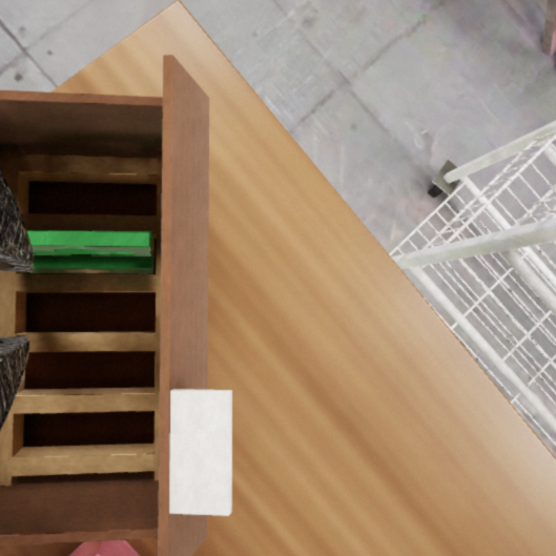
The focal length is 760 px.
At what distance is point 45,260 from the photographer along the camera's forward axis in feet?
1.175

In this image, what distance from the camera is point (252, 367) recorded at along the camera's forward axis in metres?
0.426

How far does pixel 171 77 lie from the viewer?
0.256m

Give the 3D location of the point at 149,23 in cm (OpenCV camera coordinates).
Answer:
(-7.2, -14.3, 42.5)

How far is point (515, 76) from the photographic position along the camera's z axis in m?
1.424

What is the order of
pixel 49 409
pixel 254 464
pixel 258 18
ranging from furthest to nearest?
pixel 258 18
pixel 254 464
pixel 49 409

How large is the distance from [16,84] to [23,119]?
104.9 centimetres

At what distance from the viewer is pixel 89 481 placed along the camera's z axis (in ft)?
1.253

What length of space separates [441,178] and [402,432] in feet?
3.148

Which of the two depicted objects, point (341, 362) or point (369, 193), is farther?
point (369, 193)

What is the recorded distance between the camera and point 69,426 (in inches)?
16.02

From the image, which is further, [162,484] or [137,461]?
[137,461]

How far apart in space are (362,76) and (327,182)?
1002 mm

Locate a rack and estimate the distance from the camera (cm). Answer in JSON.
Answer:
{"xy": [553, 227], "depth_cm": 60.3}

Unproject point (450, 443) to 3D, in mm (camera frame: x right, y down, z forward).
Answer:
(100, 96, 441)

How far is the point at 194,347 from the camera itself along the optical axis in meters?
0.284

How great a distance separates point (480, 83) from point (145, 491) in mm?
1233

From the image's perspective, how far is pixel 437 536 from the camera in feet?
1.434
